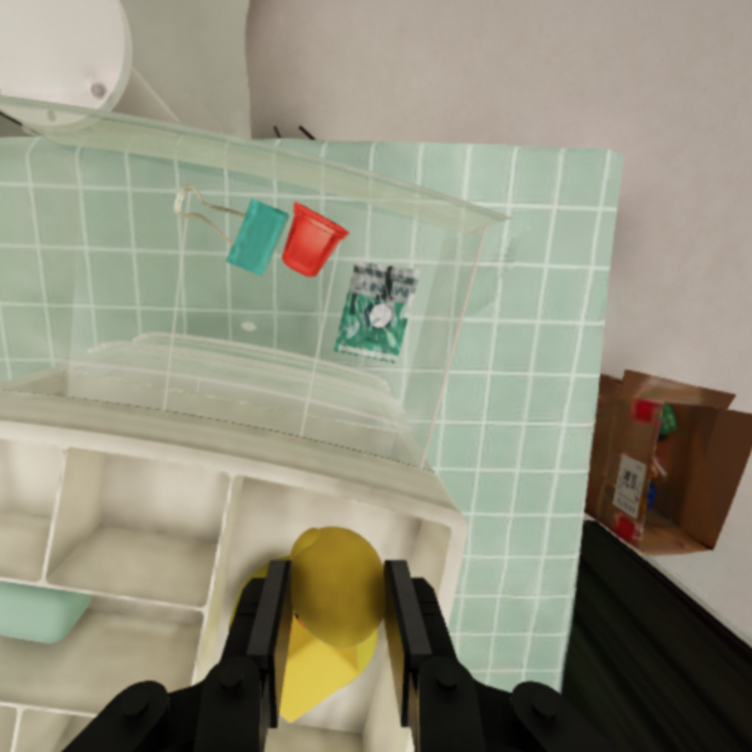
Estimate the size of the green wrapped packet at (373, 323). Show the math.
Physical size ~ 4.9 cm
Endpoints: (365, 356), (388, 266)
Apparent size = sqrt((388 - 365)**2 + (356 - 266)**2) = 93 px
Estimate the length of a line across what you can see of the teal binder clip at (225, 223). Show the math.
Physical size ~ 5.5 cm
Endpoints: (174, 202), (276, 245)
Apparent size = sqrt((276 - 174)**2 + (245 - 202)**2) = 111 px
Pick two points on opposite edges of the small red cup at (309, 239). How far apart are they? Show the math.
Physical size ~ 2.9 cm
Endpoints: (292, 270), (323, 215)
Apparent size = sqrt((323 - 292)**2 + (270 - 215)**2) = 63 px
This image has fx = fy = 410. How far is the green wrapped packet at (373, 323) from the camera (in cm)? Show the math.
Distance = focal length * physical size / apparent size = 410 * 4.9 / 93 = 21.6 cm
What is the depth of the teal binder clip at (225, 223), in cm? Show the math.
Distance = focal length * physical size / apparent size = 410 * 5.5 / 111 = 20.3 cm
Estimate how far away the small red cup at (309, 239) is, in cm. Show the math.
Distance = focal length * physical size / apparent size = 410 * 2.9 / 63 = 18.9 cm
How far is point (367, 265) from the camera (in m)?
0.212
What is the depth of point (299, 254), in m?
0.193
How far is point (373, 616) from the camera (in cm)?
12.2
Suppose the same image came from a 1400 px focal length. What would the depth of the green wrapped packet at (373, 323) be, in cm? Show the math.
Distance = focal length * physical size / apparent size = 1400 * 4.9 / 93 = 73.8 cm
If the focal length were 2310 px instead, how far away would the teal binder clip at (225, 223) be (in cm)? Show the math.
Distance = focal length * physical size / apparent size = 2310 * 5.5 / 111 = 114.5 cm
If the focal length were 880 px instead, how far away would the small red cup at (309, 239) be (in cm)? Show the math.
Distance = focal length * physical size / apparent size = 880 * 2.9 / 63 = 40.5 cm
